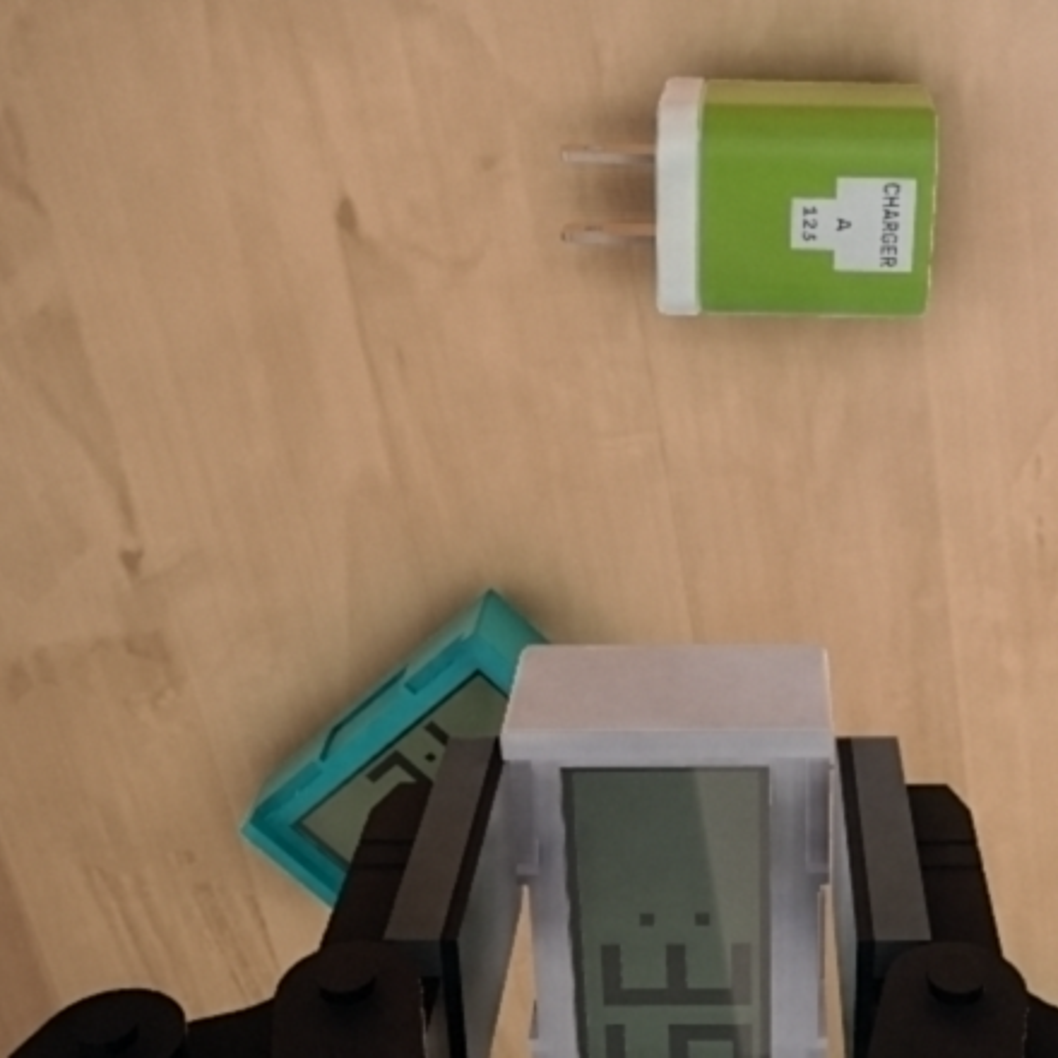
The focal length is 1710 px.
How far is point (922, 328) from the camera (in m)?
0.290
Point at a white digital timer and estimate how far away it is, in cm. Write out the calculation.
Pixel: (664, 746)
Edge pixels: (516, 851), (828, 851)
Size in pixels = 828 - 516 = 312 px
Real size ≈ 3.3 cm
Depth = focal length * real size / size in pixels = 1710 * 3.3 / 312 = 18.1 cm
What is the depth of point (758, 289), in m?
0.256
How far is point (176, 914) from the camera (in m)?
0.342
